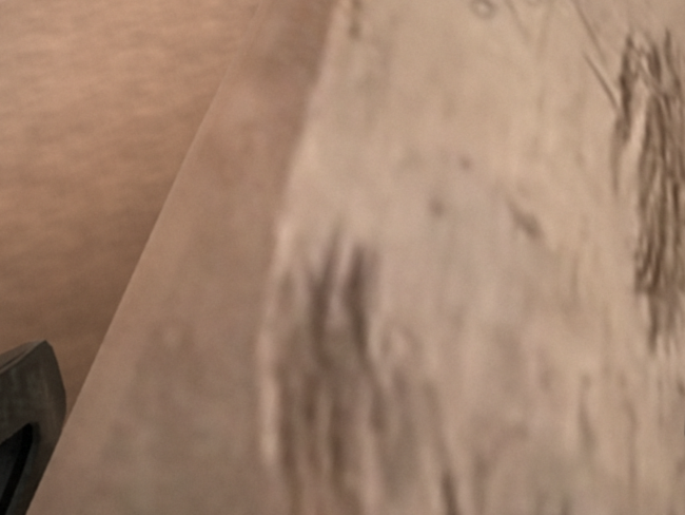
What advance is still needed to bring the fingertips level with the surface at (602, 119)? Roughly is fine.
It's 8 centimetres.
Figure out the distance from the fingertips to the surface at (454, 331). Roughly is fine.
It measures 3 centimetres.
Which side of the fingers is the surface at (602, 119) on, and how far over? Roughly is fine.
6 centimetres to the right, roughly.
